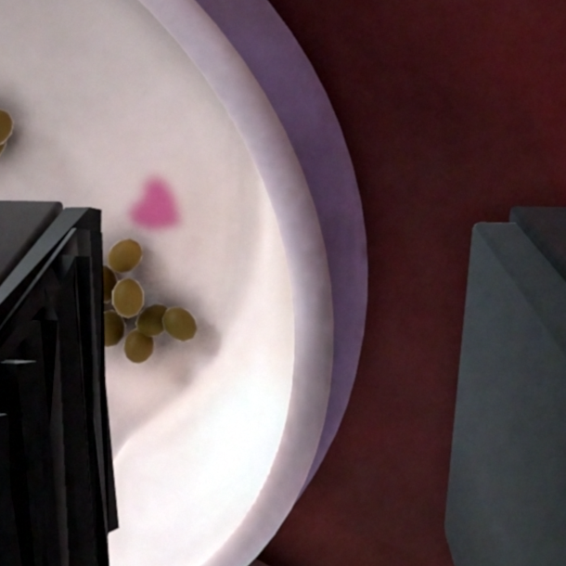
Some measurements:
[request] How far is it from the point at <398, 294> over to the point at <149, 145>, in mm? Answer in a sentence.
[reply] The direct distance between the point at <398, 294> and the point at <149, 145> works out to 35 millimetres.
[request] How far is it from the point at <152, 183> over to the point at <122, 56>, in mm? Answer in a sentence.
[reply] The direct distance between the point at <152, 183> and the point at <122, 56> works out to 15 millimetres.
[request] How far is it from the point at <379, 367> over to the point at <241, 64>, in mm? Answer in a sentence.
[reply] The direct distance between the point at <379, 367> and the point at <241, 64> works out to 58 millimetres.
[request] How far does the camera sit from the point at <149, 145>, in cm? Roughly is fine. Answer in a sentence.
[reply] The point at <149, 145> sits 12 centimetres from the camera.
